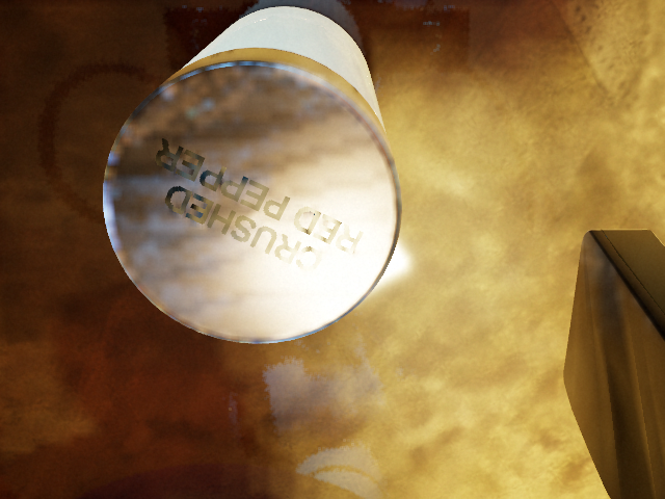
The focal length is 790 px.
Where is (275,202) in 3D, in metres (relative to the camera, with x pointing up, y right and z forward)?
(0.007, -0.008, 0.112)

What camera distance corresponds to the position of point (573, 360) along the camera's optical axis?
90 millimetres

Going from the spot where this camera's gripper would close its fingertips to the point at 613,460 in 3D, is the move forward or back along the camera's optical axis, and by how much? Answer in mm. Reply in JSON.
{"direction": "back", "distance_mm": 20}

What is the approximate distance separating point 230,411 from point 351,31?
11.5 cm

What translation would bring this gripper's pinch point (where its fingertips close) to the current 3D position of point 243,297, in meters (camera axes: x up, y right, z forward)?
(-0.004, -0.007, 0.021)

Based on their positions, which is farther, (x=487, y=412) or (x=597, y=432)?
(x=487, y=412)

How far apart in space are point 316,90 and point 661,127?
129 mm

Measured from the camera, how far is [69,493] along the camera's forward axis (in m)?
0.245

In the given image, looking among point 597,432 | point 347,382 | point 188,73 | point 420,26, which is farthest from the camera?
point 347,382

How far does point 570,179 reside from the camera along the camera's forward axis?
20.8 centimetres

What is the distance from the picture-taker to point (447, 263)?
217mm

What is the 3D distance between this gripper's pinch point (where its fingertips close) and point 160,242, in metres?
0.026

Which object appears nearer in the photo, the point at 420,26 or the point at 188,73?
the point at 188,73

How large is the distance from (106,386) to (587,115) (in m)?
0.154

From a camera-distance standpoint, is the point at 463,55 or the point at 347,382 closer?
the point at 463,55

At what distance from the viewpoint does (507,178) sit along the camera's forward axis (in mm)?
208

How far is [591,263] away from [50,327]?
0.586 feet

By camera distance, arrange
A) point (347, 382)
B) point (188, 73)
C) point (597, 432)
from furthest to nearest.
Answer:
point (347, 382)
point (188, 73)
point (597, 432)

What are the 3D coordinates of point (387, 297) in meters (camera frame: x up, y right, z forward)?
(-0.014, 0.015, 0.220)

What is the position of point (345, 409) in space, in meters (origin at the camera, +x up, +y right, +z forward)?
(-0.047, 0.004, 0.234)

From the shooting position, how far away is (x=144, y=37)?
7.65 inches

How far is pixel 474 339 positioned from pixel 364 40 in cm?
9.0

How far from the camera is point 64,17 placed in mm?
193

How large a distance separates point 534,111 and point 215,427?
12.9cm

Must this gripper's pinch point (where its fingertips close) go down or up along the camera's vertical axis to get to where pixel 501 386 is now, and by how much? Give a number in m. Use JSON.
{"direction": "down", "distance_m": 0.037}

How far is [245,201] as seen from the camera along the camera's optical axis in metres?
0.112

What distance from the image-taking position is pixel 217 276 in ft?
0.384
